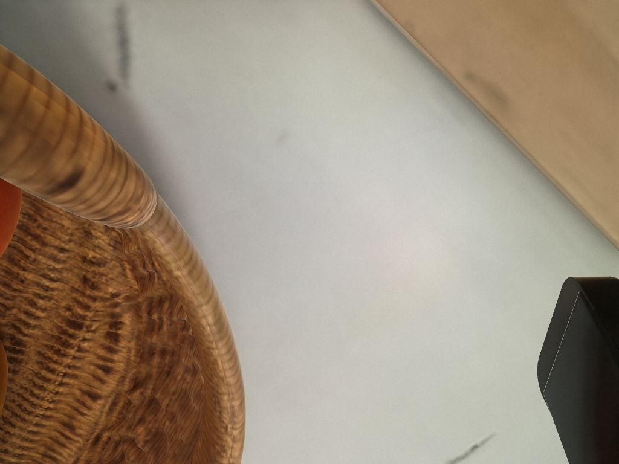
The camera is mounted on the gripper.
Is the spot at column 375, row 99 or is the spot at column 276, row 341 the farther one from the camera? Answer in a sentence.
=> As for the spot at column 375, row 99 and the spot at column 276, row 341, the farther away is the spot at column 276, row 341.
does the spot at column 569, row 282 sit closer to the lens than the spot at column 297, row 272 does
=> Yep
Tell me the distance between the camera and the spot at column 519, row 441. Give it in centimetres. Answer in a sentence.
=> Along the camera's viewing axis, the spot at column 519, row 441 is 32.8 centimeters out.
